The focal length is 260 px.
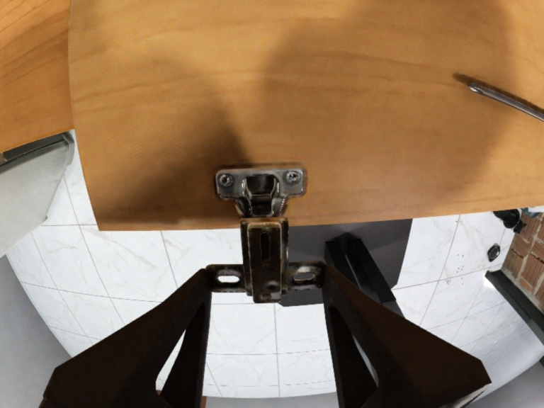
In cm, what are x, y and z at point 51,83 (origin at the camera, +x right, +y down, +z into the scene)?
(-15.8, -8.6, 12.0)

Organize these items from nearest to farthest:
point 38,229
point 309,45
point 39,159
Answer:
1. point 309,45
2. point 39,159
3. point 38,229

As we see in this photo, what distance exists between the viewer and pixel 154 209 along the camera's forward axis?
5.08 inches

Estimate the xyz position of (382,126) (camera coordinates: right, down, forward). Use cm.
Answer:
(5.6, -3.9, 11.7)

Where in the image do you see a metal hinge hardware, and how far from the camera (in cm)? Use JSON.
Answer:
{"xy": [263, 261], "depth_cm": 9.7}

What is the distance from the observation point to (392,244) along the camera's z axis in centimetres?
97.6

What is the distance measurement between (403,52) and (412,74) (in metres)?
0.012

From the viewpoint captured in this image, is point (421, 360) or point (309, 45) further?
point (309, 45)

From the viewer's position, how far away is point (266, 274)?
96 mm

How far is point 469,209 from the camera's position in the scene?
0.140 metres

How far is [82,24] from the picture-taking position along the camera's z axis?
3.31 inches

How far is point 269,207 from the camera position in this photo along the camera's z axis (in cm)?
13.4

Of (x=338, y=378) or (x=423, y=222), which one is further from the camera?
(x=423, y=222)

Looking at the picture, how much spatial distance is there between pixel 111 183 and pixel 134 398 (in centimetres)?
11.5

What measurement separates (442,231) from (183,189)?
1.548m

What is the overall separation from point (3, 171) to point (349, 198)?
1.130 m

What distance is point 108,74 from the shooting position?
0.098 m

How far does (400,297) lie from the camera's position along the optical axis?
1.446 metres
